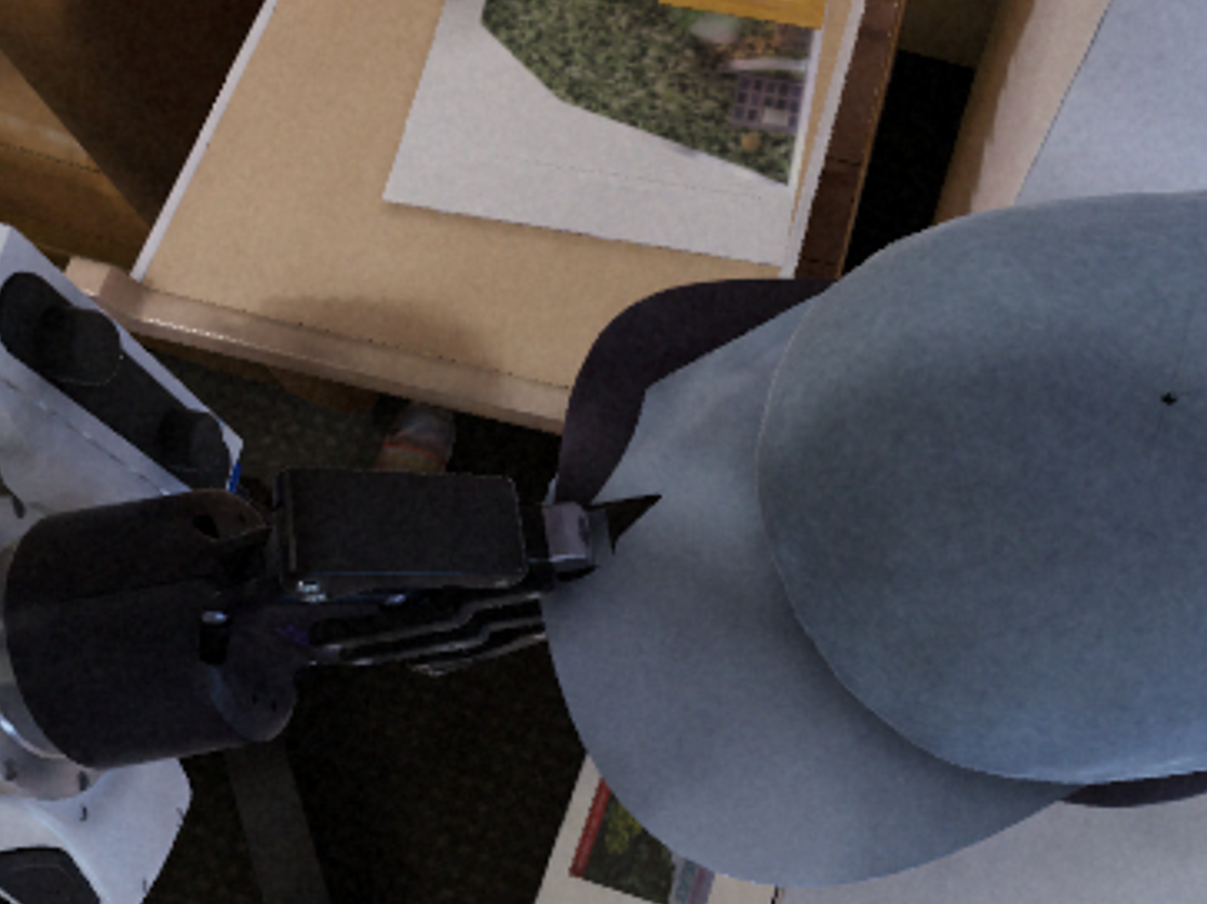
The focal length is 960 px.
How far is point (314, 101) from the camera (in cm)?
55.5
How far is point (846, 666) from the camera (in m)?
0.241
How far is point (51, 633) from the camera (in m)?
0.240
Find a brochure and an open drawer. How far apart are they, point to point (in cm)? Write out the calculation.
Brochure: pixel (533, 44), depth ≈ 56.4 cm
Open drawer: pixel (334, 294), depth ≈ 51.9 cm
Offset across the image ≈ 18.9 cm
Depth offset = 56.4 − 51.9 = 4.5 cm
Distance = √(offset across the image² + depth offset²) = √(18.9² + 4.5²) = 19.4 cm
